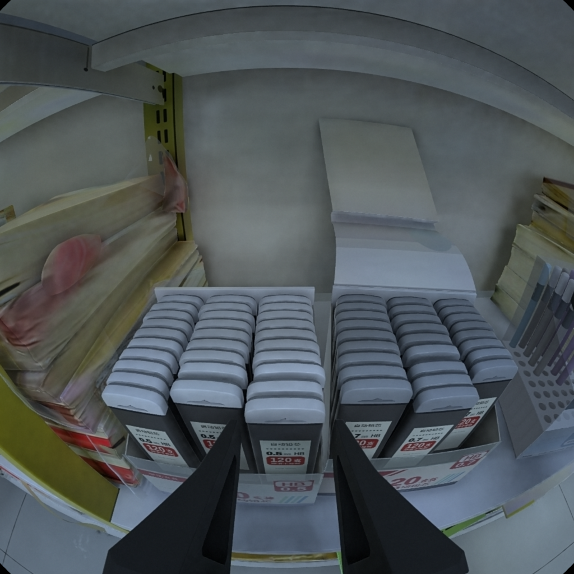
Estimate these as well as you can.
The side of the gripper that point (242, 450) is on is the left.
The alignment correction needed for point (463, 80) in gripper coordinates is 18.9 centimeters right and 20.9 centimeters up.
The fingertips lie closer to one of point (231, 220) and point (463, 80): point (231, 220).
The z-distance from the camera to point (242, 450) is 13.3 centimeters.
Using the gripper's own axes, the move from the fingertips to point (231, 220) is 7.1 centimeters left, 1.9 centimeters up and 27.6 centimeters forward.
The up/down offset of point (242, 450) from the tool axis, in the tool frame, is 4.0 centimeters down.
